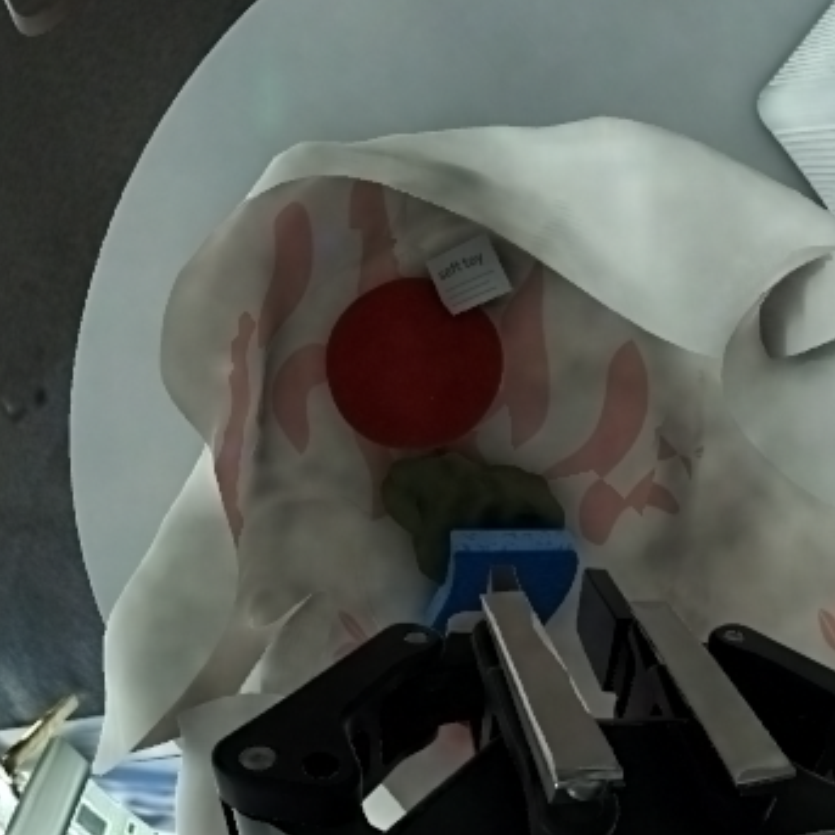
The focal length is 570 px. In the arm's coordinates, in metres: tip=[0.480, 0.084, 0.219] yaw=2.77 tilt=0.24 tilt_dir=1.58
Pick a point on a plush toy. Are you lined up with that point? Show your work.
Plush toy: at (415, 373)
Where the gripper would land: (485, 435)
Offset right in the image ≈ -0.039 m
Offset up in the image ≈ 0.050 m
Image right, in the arm's axes = (cos(yaw), sin(yaw)) = (cos(2.77), sin(2.77)) = (-0.932, 0.363)
Image up, in the arm's axes = (-sin(yaw), cos(yaw)) = (-0.363, -0.932)
Move = offset right × image right + offset up × image up = -0.039 × (-0.932, 0.363) + 0.050 × (-0.363, -0.932) = (0.018, -0.061) m
Goal = tip + move = (0.480, 0.084) + (0.018, -0.061) = (0.498, 0.023) m
Length of the move = √(0.018² + (-0.061)²) = 0.064 m
Lined up (within 0.02 m)? 0.064 ≥ 0.02, so no
